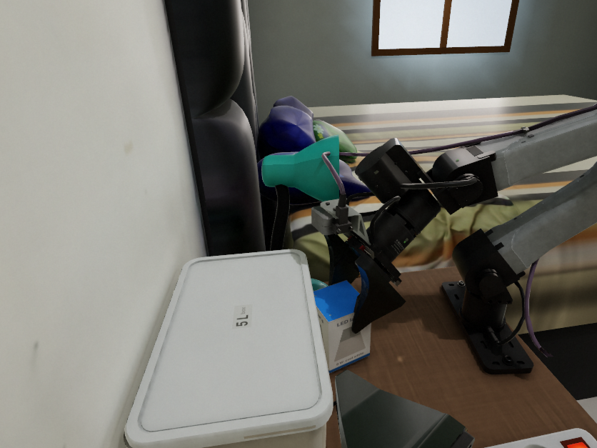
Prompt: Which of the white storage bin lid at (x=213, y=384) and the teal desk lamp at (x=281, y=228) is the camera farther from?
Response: The teal desk lamp.

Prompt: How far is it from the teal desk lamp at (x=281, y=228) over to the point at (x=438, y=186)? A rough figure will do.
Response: Roughly 25 cm.

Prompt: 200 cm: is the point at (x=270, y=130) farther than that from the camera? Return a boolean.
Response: False

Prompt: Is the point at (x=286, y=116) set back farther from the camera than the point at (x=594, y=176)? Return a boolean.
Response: True

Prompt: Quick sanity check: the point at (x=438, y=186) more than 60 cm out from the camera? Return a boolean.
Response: False

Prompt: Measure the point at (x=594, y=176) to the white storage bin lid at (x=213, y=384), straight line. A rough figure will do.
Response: Roughly 52 cm.

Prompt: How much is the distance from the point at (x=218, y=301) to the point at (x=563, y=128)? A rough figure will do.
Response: Roughly 46 cm.

